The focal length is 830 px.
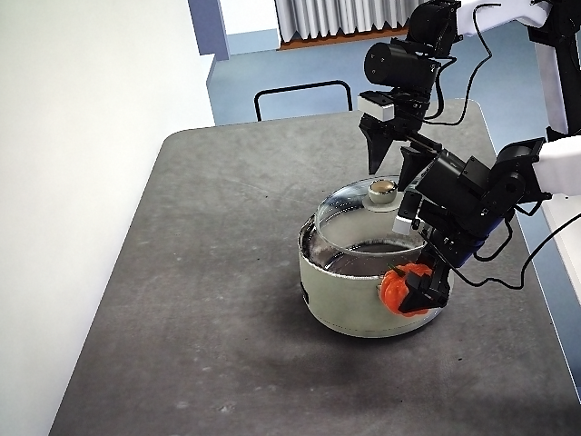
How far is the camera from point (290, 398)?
1.23 meters

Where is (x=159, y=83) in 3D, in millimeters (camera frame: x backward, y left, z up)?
(-2081, 329, 339)

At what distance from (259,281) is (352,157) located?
45.5 cm

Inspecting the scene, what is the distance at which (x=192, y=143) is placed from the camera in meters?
2.00

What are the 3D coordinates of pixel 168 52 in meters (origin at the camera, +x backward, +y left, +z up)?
(-2.204, 0.325, 0.441)

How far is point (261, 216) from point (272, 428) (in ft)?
1.88

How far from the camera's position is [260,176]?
71.19 inches

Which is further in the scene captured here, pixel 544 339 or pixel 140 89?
pixel 140 89

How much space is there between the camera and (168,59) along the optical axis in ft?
7.21

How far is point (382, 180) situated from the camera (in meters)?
1.33

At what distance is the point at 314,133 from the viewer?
6.381 ft

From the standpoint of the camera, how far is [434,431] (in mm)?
1135

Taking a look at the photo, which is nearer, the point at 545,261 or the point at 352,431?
the point at 352,431

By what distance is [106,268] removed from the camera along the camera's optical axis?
1.57m

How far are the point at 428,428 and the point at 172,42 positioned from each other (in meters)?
1.45

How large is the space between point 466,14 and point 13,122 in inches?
27.38

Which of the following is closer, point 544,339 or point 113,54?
point 544,339

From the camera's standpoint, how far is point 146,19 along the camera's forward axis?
2.02 m

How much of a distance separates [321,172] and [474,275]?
49.0cm

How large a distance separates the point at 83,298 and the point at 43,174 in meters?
0.24

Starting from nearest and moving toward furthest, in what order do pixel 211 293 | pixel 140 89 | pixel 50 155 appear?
pixel 50 155 → pixel 211 293 → pixel 140 89

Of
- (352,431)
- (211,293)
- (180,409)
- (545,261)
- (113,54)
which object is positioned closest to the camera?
(352,431)

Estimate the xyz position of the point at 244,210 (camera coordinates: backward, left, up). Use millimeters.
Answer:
(-1699, 94, 16)
